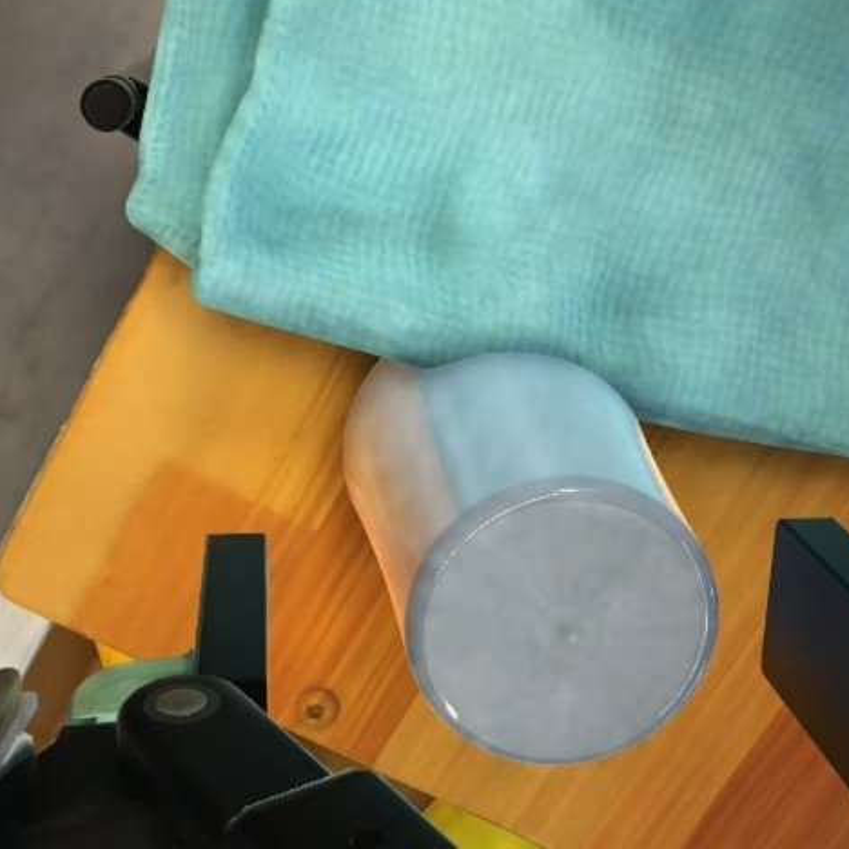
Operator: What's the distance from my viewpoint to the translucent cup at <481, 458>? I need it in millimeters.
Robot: Depth: 171 mm.
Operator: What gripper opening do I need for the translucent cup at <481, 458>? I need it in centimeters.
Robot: I'd say 3.7 cm.
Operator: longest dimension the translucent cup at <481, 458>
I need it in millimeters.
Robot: Estimated 60 mm.
